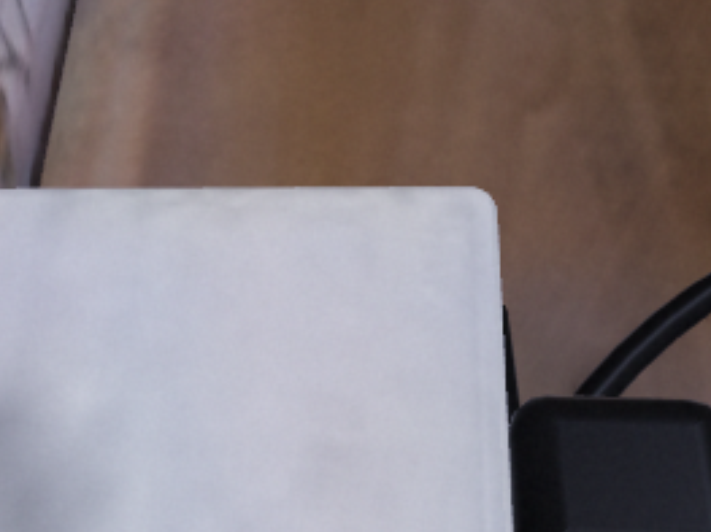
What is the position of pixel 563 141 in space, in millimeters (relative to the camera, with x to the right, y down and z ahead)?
(35, -21, 207)

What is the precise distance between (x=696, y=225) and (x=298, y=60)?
2.93 inches

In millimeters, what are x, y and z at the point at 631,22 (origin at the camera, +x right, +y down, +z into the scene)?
(49, -44, 222)

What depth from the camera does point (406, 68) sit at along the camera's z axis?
216 mm

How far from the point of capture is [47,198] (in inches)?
5.60

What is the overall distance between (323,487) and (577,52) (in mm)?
122

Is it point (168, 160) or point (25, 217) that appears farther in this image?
point (168, 160)

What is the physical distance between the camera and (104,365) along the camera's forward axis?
0.129 metres

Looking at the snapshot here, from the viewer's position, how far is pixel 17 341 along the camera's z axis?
13.1cm

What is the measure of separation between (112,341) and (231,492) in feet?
0.077

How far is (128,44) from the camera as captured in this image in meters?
0.220

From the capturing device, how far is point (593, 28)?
0.726 feet

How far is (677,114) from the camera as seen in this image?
0.689ft

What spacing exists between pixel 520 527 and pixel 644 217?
8.1 cm

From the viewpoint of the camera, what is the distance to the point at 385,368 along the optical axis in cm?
12.9

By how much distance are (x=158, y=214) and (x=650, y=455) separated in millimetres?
62

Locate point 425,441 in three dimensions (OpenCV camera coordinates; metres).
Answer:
(0.007, 0.018, 0.124)

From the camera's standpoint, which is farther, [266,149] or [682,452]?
[266,149]

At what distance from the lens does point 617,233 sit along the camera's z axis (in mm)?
197

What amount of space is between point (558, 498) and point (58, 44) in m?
0.155
